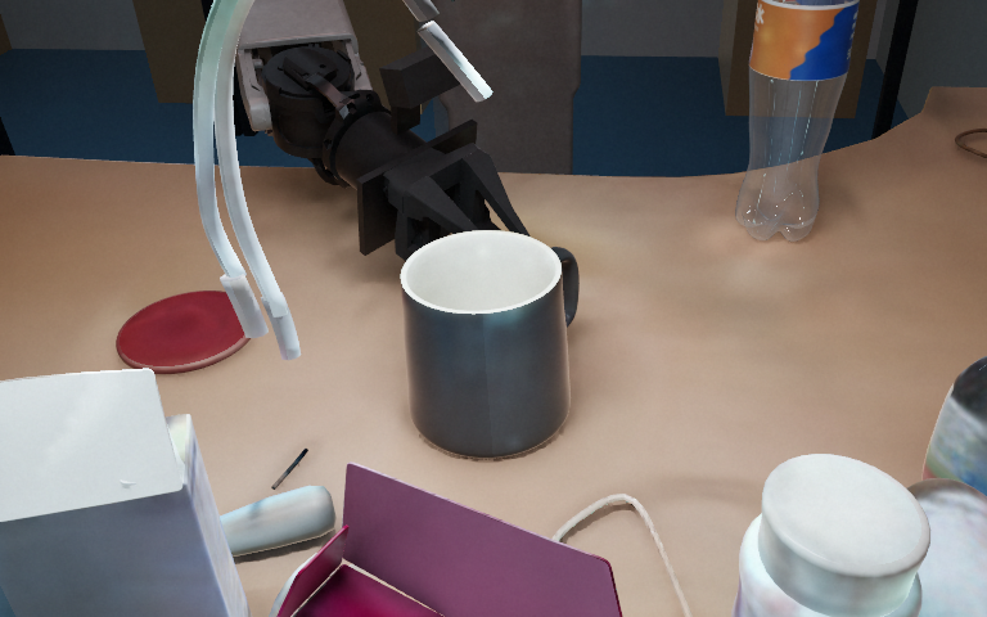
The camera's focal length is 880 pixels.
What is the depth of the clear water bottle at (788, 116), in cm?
61.5
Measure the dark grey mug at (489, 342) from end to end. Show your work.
Real size ≈ 13.2 cm
Opposite edges: (489, 230), (489, 458)
Apparent size = 458 - 230 = 228 px
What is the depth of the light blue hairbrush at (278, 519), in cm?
44.0
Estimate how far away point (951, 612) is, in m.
0.342
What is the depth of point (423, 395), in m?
0.490
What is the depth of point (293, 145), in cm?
65.9
